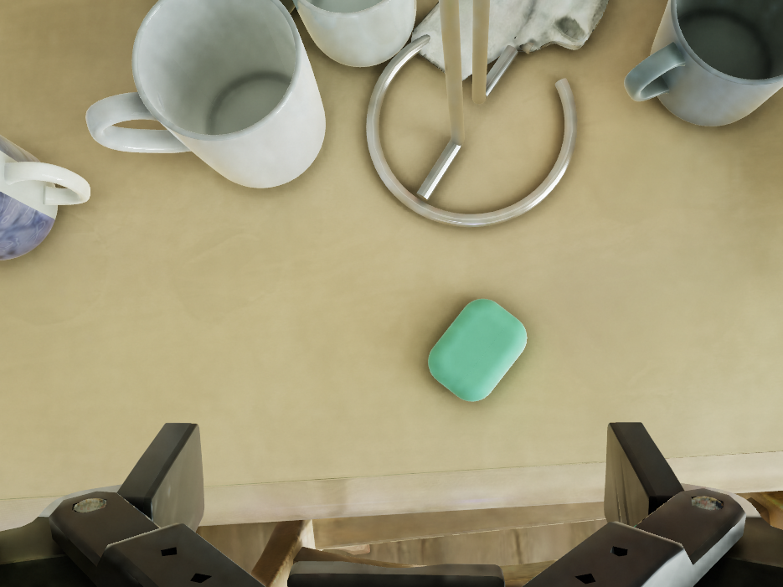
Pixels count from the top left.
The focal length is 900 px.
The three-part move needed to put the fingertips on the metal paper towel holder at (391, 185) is 0.017 m left, 0.020 m up and 0.387 m forward.
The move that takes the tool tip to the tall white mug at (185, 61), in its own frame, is 0.135 m left, 0.094 m up and 0.359 m forward.
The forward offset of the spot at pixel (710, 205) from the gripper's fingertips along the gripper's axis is 0.382 m.
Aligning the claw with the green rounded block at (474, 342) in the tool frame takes 0.035 m right and 0.070 m down.
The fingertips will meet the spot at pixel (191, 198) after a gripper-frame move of 0.147 m left, 0.010 m up and 0.399 m forward.
